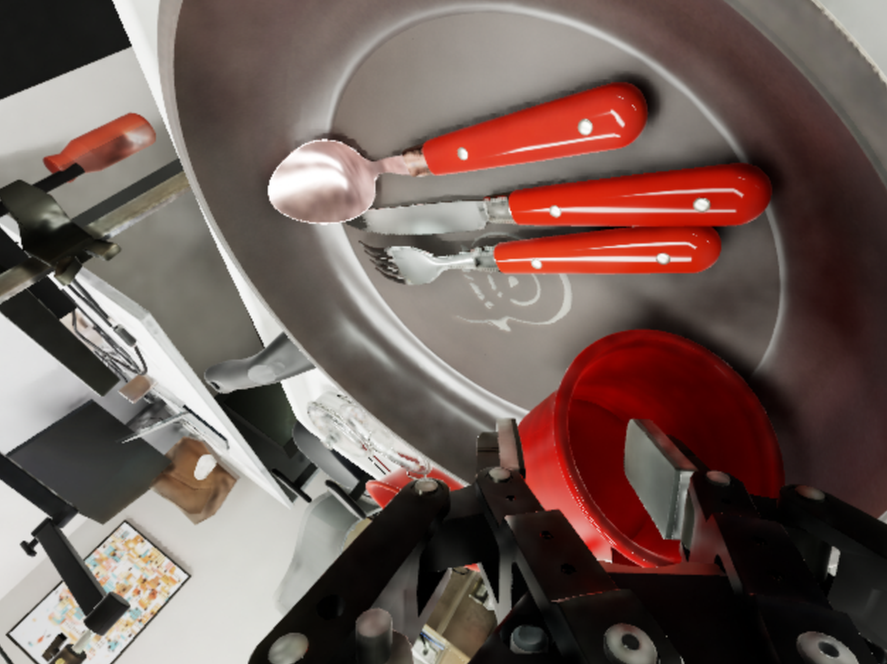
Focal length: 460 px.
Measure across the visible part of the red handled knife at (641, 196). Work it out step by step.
Physical size ≈ 13.3 cm
Edges: (428, 203), (772, 192)
Size in the image = √((772 - 428)² + (203 - 192)²) = 344 px
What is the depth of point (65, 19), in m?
0.343
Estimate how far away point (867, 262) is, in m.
0.124
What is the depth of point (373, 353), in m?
0.334
